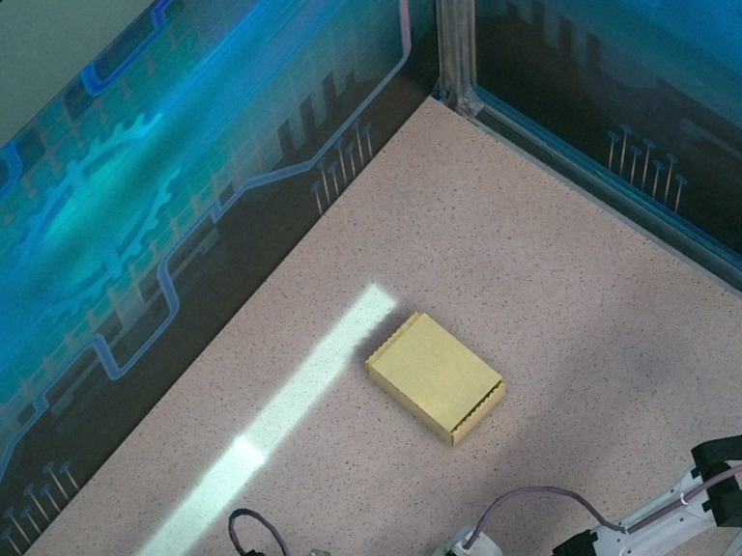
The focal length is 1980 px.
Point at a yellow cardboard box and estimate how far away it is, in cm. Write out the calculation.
Location: (416, 356)
Edge pixels: (389, 337), (483, 416)
Size in the image = sqrt((483 - 389)**2 + (416 - 337)**2) = 123 px
Physical size ~ 16.0 cm
Distance from the camera = focal length * physical size / size in the image = 1980 * 16.0 / 123 = 257.6 cm
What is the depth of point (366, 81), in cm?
258.6
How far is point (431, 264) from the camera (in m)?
2.68
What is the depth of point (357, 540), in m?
2.52
